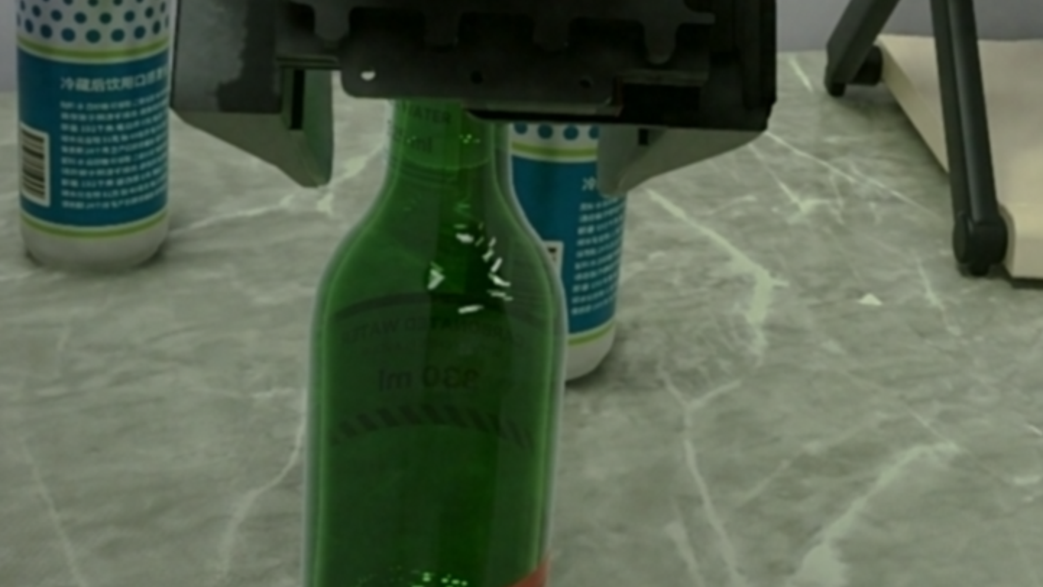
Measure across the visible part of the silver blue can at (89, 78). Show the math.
Physical span ≈ 5.2 cm
Edges: (15, 78), (168, 78)
Span in pixels = 168 - 15 = 153 px
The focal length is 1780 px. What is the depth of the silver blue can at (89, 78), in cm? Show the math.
Depth = focal length * physical span / span in pixels = 1780 * 5.2 / 153 = 60.5 cm
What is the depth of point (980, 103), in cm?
74.3
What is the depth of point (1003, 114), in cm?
84.1
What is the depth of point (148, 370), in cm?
58.7
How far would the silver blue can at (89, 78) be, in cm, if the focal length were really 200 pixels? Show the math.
Depth = focal length * physical span / span in pixels = 200 * 5.2 / 153 = 6.8 cm
